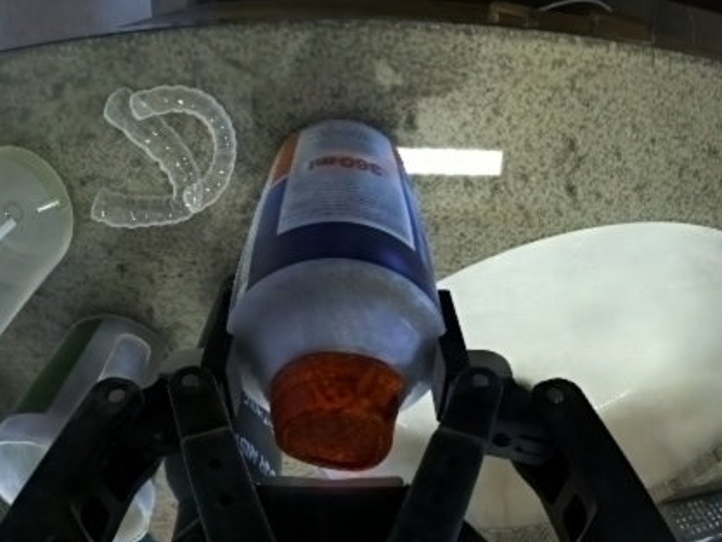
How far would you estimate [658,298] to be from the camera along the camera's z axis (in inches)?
18.05

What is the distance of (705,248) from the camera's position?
38.5cm

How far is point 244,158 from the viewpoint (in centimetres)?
24.4

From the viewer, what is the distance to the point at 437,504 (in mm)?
93

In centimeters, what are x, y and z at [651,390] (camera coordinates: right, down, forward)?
(32.4, 13.5, 51.8)

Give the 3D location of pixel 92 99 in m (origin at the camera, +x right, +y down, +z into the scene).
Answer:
(-0.129, -0.082, 0.222)

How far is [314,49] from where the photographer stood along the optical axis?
0.715 feet

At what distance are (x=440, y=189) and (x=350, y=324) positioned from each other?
14.4 cm

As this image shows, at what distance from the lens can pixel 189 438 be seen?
0.339 ft

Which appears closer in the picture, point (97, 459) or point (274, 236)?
point (97, 459)

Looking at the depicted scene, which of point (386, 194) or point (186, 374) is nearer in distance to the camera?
point (186, 374)

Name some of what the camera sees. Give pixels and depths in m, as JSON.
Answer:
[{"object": "bottle", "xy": [341, 269], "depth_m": 0.132}, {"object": "clear dental aligners", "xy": [134, 208], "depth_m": 0.245}]

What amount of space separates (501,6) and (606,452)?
35.0 cm

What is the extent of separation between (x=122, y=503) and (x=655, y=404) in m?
0.561

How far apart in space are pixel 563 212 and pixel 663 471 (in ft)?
1.229

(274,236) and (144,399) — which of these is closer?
(144,399)

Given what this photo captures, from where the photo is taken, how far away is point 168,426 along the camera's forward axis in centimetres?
12.2

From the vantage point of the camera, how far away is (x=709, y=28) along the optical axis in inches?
39.63
